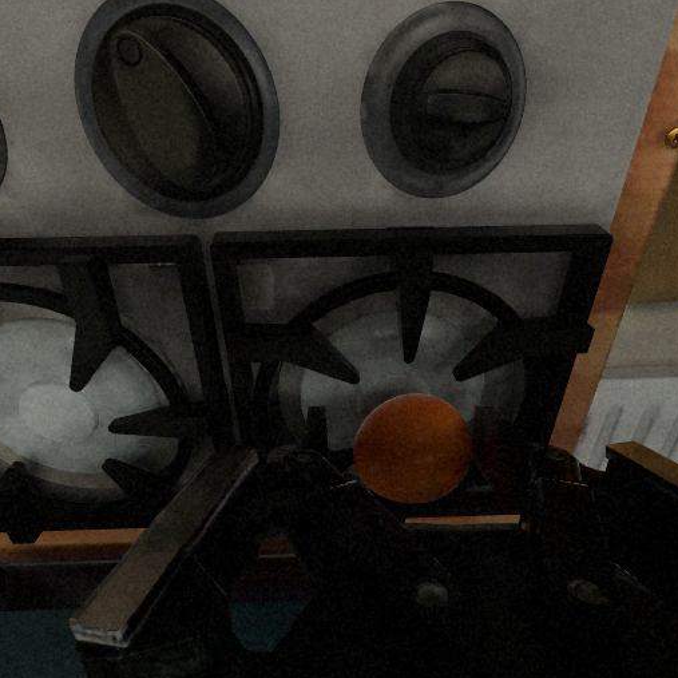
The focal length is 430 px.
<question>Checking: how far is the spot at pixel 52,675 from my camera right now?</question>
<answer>6.2 inches.</answer>
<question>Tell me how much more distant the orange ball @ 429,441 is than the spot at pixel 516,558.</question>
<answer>2.3 inches.</answer>
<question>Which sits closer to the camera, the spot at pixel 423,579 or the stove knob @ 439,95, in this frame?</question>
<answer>The spot at pixel 423,579.</answer>
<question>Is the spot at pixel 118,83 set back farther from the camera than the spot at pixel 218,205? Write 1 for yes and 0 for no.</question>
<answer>0</answer>
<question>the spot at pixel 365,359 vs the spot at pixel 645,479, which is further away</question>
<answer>The spot at pixel 365,359.</answer>
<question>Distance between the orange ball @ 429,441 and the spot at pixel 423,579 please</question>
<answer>3.0 inches.</answer>
